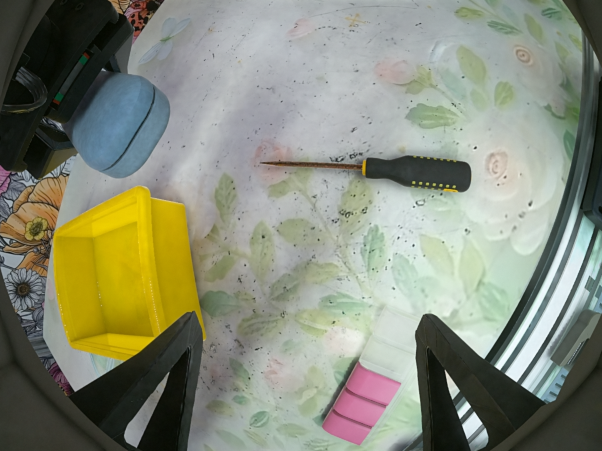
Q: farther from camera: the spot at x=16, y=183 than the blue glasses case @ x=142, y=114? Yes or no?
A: Yes
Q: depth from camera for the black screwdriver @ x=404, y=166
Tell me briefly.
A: The black screwdriver @ x=404, y=166 sits about 206 millimeters away.
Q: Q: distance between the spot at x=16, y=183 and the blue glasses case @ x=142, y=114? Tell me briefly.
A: I'd say 512 millimeters.
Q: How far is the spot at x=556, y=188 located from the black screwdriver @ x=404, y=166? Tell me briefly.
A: Just about 168 millimeters.
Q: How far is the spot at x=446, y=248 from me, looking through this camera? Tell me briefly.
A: 215 millimeters from the camera.
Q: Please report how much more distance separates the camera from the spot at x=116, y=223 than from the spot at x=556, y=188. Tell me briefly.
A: Depth difference is 126 millimeters.
